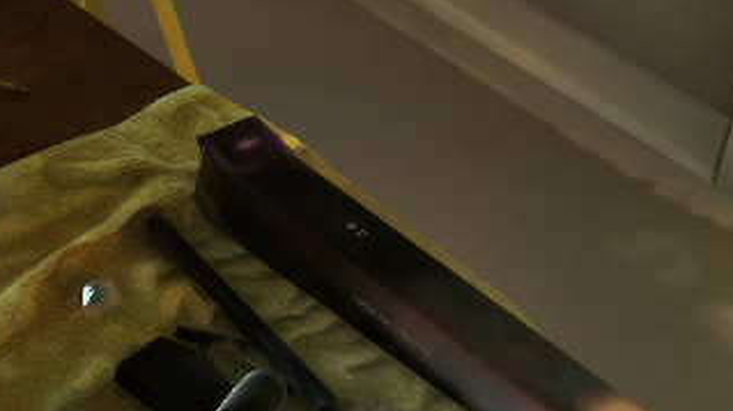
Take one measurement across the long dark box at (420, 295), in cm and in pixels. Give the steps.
Real size ~ 10.6 cm
Endpoints: (380, 348), (444, 264)
Apparent size = sqrt((444 - 380)**2 + (348 - 264)**2) = 106 px
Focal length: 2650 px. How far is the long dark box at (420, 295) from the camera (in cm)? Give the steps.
Distance from the camera = focal length * real size / apparent size = 2650 * 10.6 / 106 = 265.0 cm
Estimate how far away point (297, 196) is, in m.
2.675
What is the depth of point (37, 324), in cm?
258.7
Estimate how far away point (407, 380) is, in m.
2.589
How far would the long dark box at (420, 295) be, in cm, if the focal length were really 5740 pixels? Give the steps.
Distance from the camera = focal length * real size / apparent size = 5740 * 10.6 / 106 = 574.0 cm
